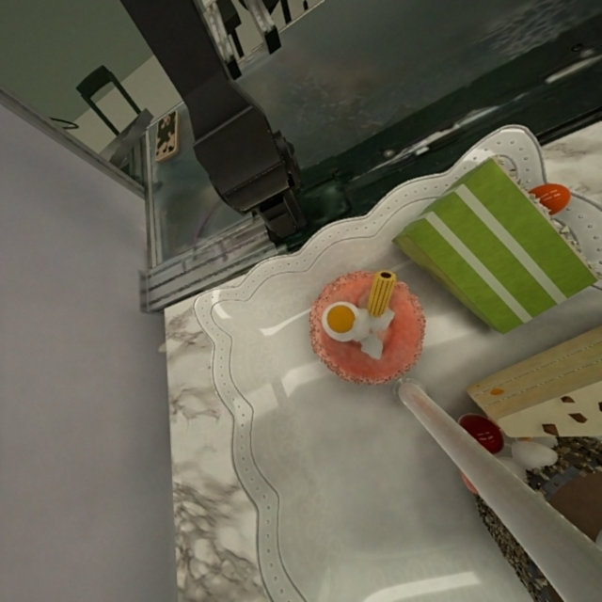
> What is the distance between the camera and the point at 462,244? I need it in metres.
0.072
> What is the distance between the camera and the green cake slice located at 522,258? I need it in metres.
0.070
> What is the distance between the camera and the cream-coloured cake slice located at 546,403? I need it in metres.
0.055
> What is the distance between the camera and the black chair located at 99,80? I need it in metres.
0.907
